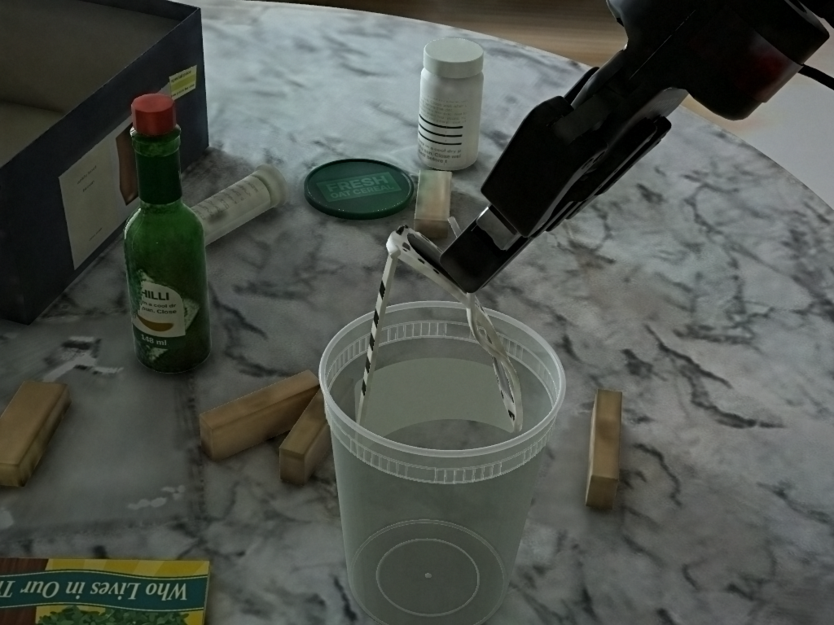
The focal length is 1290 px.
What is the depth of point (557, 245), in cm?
94.5
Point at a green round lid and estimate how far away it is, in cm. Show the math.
Location: (322, 188)
Edges: (303, 189), (413, 189)
Size in pixels = 413 − 303 = 110 px
True size ≈ 8.4 cm
Distance = focal length × true size ÷ size in pixels = 1290 × 8.4 ÷ 110 = 98.5 cm
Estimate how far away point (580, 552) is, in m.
0.694
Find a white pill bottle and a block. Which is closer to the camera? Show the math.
White pill bottle: at (438, 114), depth ≈ 99.8 cm
Block: at (219, 430), depth ≈ 72.8 cm
Depths: 72.8 < 99.8
Closer to the camera: block
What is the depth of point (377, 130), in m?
1.079
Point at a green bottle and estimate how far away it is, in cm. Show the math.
Location: (162, 336)
Edges: (123, 252), (205, 246)
Size in pixels = √((205 − 123)² + (252 − 246)²) = 82 px
True size ≈ 4.7 cm
Distance = focal length × true size ÷ size in pixels = 1290 × 4.7 ÷ 82 = 73.9 cm
